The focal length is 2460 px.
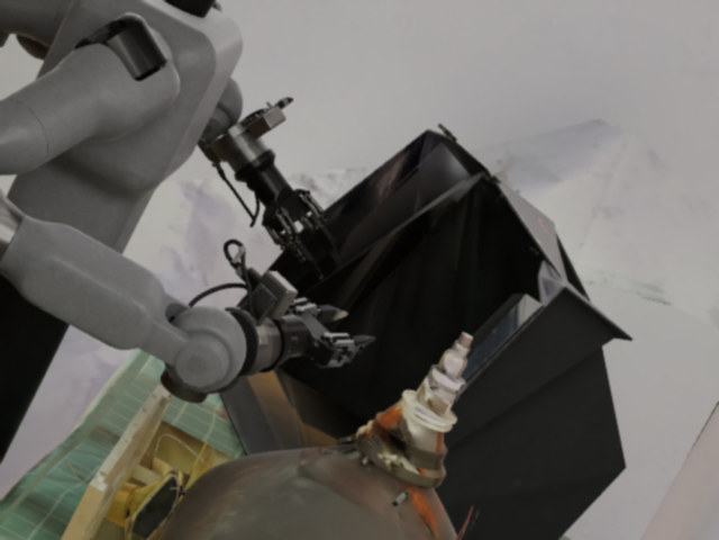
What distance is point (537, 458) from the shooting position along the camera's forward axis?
358.2 cm

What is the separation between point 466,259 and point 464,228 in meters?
0.048

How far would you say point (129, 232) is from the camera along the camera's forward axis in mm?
3236

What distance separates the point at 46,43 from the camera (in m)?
3.455

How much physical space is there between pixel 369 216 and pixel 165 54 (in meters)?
1.040

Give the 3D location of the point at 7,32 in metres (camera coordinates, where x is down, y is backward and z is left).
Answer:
(-0.338, -3.501, 0.502)

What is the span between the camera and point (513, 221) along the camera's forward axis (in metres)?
3.891

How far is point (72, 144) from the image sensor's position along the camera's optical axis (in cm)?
286.8

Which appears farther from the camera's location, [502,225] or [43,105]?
[502,225]

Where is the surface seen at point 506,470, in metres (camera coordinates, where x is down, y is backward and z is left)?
(0.291, -3.567, -0.213)

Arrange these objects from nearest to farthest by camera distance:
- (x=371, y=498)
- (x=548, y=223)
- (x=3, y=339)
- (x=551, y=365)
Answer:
(x=371, y=498) → (x=3, y=339) → (x=551, y=365) → (x=548, y=223)

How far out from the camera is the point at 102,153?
10.020ft

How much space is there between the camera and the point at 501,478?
3.565 meters

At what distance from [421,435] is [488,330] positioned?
20.70 inches

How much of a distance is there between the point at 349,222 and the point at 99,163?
37.68 inches

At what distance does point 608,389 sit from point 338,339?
793mm

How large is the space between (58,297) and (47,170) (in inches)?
16.91

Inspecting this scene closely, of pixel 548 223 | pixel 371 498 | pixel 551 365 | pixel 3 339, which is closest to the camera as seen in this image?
pixel 371 498

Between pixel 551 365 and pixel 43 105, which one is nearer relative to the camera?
pixel 43 105

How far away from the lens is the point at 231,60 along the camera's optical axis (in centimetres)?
318.2

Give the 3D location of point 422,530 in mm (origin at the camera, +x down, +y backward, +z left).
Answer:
(295, -2783, -72)

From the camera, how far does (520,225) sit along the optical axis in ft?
12.773

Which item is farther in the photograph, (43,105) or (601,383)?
(601,383)
